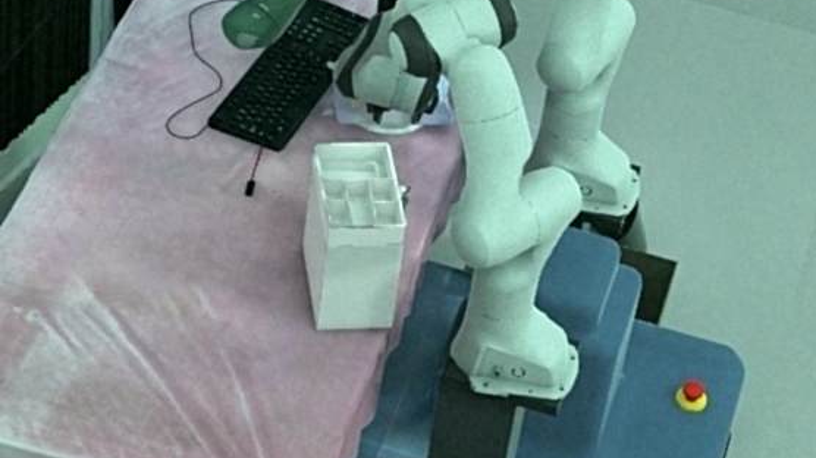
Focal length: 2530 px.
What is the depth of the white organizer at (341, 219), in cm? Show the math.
Actual span ≈ 32.9 cm
Edge pixels: (344, 328), (364, 142)
Span in pixels = √((364 − 344)² + (328 − 142)²) = 187 px
Distance from the camera = focal length × actual span ÷ span in pixels = 2530 × 32.9 ÷ 187 = 445.1 cm
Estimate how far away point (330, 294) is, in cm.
438.6
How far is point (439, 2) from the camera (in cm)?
417.7
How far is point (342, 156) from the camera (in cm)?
446.2
